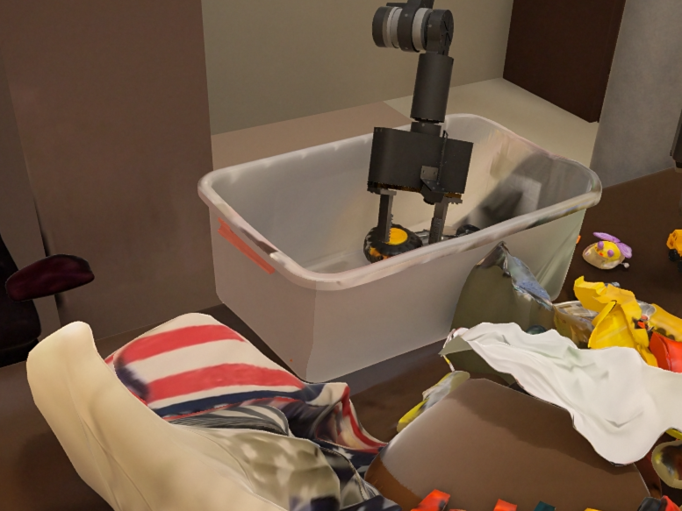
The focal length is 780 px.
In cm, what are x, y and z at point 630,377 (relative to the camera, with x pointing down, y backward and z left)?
(11.8, -75.1, -28.0)

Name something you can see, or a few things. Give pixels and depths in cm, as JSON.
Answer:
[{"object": "white cloth", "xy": [635, 391], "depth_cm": 74.0}, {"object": "cream fabric", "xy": [270, 497], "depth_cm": 59.2}]

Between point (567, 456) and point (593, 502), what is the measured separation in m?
0.047

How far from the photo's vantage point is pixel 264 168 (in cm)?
101.1

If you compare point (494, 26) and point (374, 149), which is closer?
point (374, 149)

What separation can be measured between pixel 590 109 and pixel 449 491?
2015 millimetres

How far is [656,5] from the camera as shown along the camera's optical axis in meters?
1.340

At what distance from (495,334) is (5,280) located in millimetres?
913

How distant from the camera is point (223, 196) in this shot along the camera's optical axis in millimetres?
996

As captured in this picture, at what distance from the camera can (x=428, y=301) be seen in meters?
0.913

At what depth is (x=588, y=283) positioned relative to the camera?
0.986 metres

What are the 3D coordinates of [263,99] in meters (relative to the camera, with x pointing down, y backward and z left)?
(-0.474, -2.373, 0.234)

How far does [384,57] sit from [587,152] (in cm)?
71.1

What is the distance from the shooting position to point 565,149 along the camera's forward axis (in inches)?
91.45

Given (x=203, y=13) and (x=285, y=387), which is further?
(x=203, y=13)

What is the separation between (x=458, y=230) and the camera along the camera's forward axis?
3.849 ft

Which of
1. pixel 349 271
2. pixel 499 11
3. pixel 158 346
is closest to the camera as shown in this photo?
pixel 158 346

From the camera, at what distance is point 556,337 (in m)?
0.807
